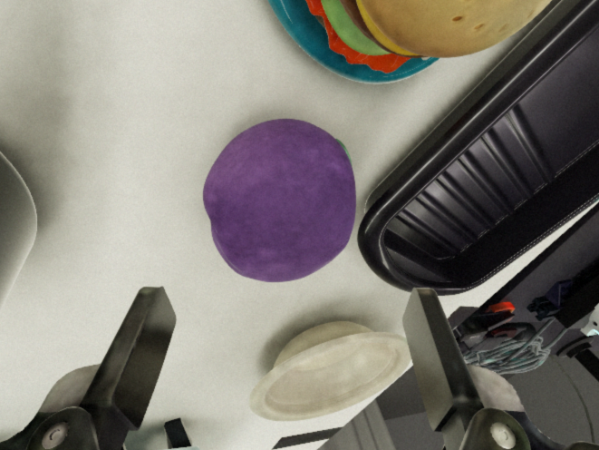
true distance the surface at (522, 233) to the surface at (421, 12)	22cm.
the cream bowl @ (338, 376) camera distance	34cm.
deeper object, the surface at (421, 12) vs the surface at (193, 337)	The surface at (193, 337).
